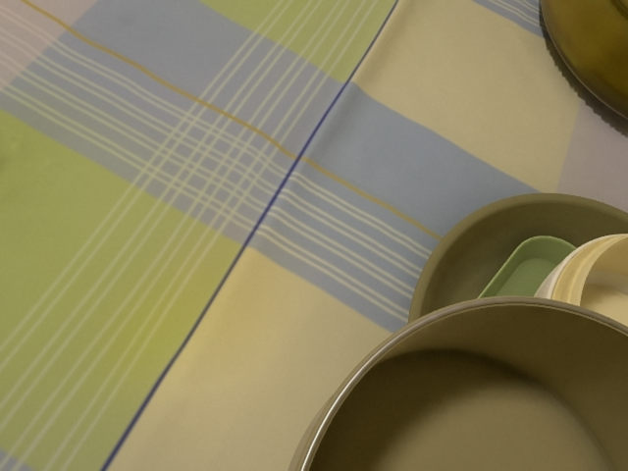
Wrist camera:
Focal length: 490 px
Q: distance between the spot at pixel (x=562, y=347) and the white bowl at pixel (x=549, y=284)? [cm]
10.5 centimeters
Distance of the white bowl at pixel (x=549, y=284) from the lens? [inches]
8.9 inches
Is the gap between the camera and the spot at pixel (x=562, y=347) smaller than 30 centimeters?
yes
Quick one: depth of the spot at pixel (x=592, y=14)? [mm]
337 millimeters
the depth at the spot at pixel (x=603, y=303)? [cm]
27.0 centimeters
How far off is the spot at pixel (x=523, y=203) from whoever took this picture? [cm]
29.1 centimeters
